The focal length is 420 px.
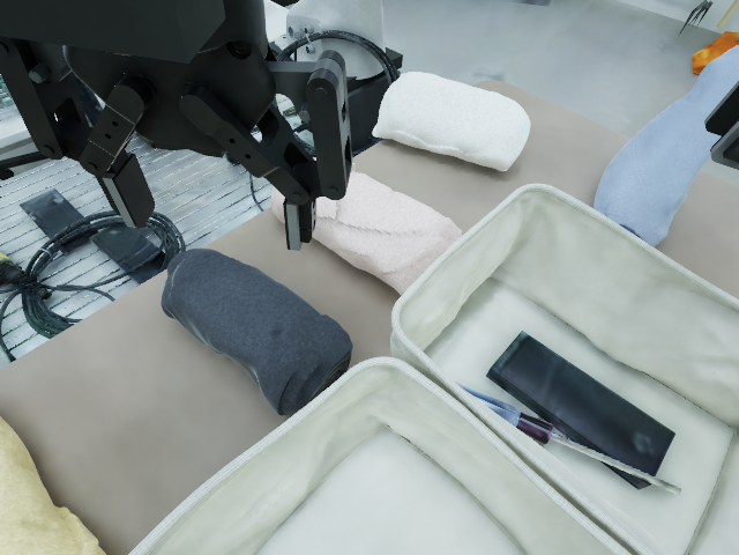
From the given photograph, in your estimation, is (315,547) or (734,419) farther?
(734,419)

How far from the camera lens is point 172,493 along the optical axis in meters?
0.346

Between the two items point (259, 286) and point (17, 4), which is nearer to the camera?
point (17, 4)

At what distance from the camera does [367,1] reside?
2.163 feet

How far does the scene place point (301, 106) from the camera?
0.563 ft

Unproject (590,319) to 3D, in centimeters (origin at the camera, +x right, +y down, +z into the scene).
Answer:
(22.3, 4.2, 41.9)

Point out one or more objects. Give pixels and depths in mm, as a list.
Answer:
- screwdriver [504, 408]: 366 mm
- dark gray rolled towel [286, 363]: 343 mm
- white rolled towel [408, 104]: 587 mm

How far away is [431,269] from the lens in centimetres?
32.5

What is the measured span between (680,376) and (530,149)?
403 mm

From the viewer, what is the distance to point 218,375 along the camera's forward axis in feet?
1.344

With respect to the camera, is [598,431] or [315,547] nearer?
[315,547]

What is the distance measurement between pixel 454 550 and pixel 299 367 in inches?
7.36

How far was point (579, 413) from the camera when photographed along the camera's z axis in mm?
373

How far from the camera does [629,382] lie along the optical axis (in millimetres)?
414

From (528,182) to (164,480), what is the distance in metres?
0.570

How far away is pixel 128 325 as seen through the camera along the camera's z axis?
1.440 feet

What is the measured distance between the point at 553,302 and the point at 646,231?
182 mm

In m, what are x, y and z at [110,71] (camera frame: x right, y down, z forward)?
(-0.102, -0.081, 0.164)
